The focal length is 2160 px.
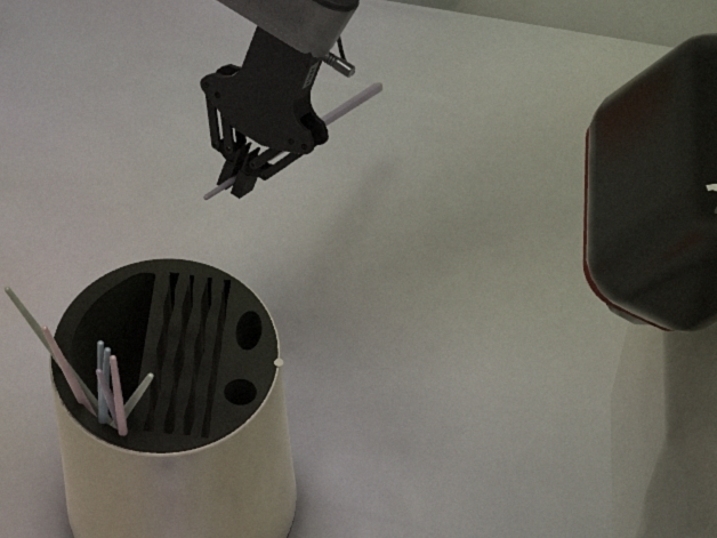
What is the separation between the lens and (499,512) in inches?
60.04

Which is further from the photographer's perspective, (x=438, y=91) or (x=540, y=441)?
(x=438, y=91)

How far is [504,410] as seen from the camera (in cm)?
157.1

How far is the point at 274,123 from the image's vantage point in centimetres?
141.4

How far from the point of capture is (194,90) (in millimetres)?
1725

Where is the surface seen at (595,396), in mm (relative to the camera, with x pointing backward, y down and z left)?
(-1580, 93, -173)

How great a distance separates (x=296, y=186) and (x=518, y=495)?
12.26 inches

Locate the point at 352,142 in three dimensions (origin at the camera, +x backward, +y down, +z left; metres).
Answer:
(-1.702, -0.100, 0.005)

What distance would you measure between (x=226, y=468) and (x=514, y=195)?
42.1 centimetres

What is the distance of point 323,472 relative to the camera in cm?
153.8

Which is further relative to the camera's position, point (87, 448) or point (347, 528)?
point (347, 528)

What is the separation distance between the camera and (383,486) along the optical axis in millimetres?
1534

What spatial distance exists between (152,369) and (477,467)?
29.8 centimetres

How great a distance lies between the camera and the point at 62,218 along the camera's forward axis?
1653 millimetres

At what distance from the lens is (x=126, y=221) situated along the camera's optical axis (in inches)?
65.09

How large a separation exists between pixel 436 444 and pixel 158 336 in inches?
10.80

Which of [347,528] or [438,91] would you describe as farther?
[438,91]
